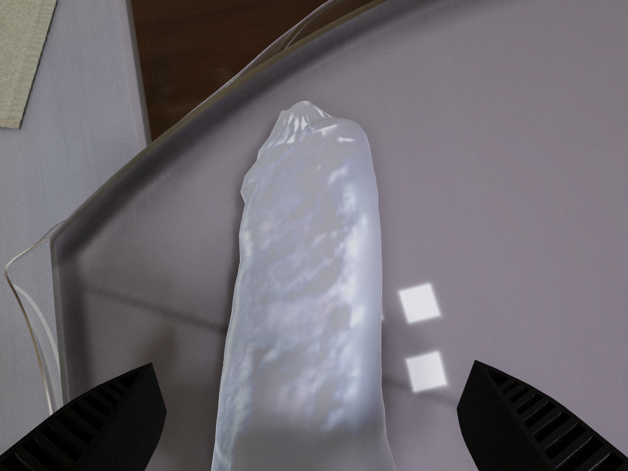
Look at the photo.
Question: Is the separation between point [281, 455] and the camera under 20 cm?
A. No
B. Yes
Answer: B. Yes

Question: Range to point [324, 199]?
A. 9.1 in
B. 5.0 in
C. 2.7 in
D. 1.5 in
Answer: B. 5.0 in

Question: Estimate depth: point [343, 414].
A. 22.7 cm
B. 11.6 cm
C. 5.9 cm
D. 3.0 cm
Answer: B. 11.6 cm

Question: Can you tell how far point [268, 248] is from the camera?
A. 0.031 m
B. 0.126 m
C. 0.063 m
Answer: B. 0.126 m

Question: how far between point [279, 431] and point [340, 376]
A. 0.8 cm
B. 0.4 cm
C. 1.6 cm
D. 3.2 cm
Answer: D. 3.2 cm

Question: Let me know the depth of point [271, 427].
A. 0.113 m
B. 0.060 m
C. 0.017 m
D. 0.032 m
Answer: A. 0.113 m

